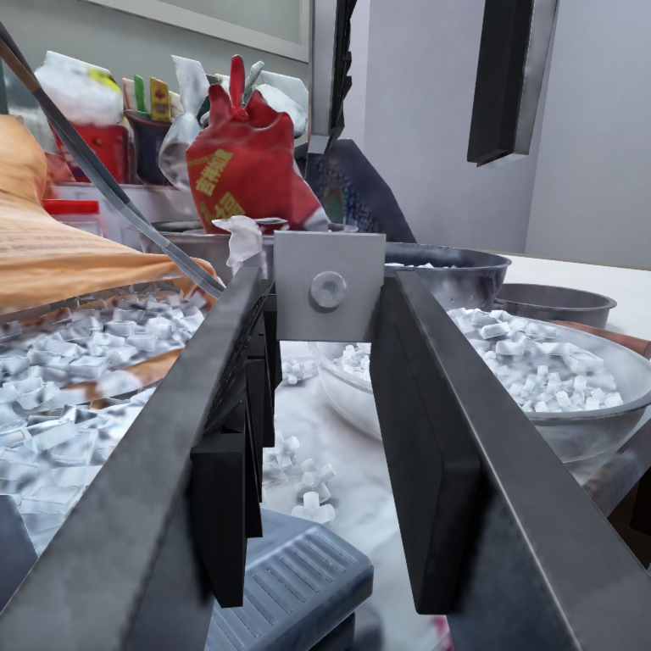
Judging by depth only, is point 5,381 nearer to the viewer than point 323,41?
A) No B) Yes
A
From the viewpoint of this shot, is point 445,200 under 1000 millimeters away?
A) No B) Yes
A
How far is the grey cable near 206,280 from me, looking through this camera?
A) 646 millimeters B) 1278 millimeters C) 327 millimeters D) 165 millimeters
C
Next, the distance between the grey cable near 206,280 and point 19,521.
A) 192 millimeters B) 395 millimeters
A
